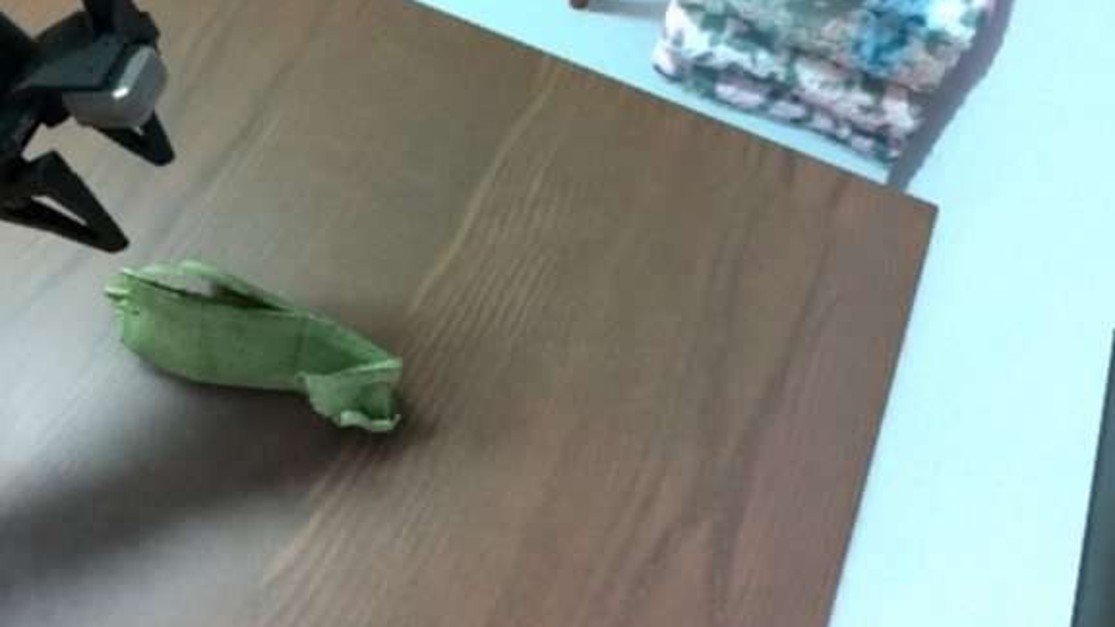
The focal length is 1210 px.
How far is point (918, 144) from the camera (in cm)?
122.9
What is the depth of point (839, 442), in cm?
87.2
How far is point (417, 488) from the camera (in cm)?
82.0
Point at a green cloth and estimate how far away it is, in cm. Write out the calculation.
Location: (306, 349)
Edges: (104, 291), (394, 387)
Apparent size = sqrt((394 - 104)^2 + (387 - 291)^2) = 305 px
Physical size ≈ 20.2 cm
Depth = focal length * physical size / apparent size = 1210 * 20.2 / 305 = 80.1 cm
